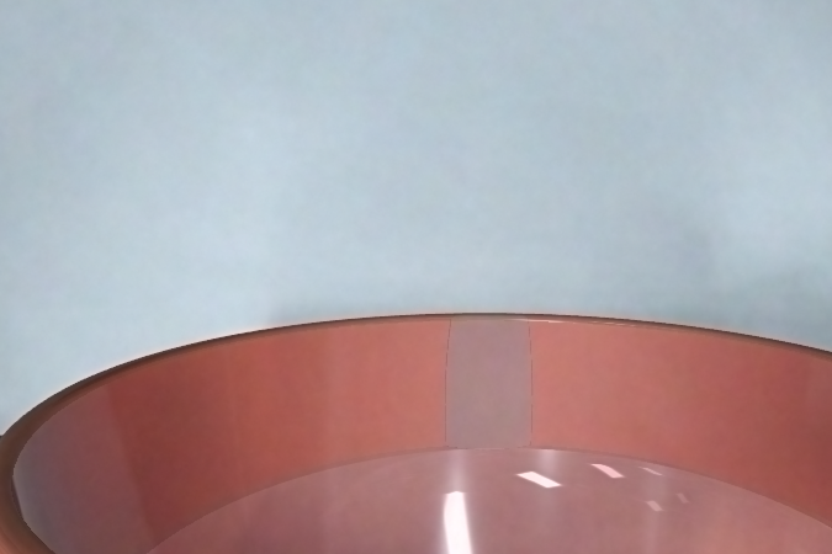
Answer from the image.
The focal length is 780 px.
(1) tool tip to point (20, 17), distance please
Solution: Distance is 3.0 inches.
(2) Say how far the tool tip is from point (6, 287).
Solution: About 2.6 inches.
(3) L/R offset to point (20, 283) from the tips?
Solution: Roughly 2.4 inches left for point (20, 283).
(4) Could you estimate how far point (20, 283) is from the camera?
Solution: Point (20, 283) sits about 3.9 inches away.
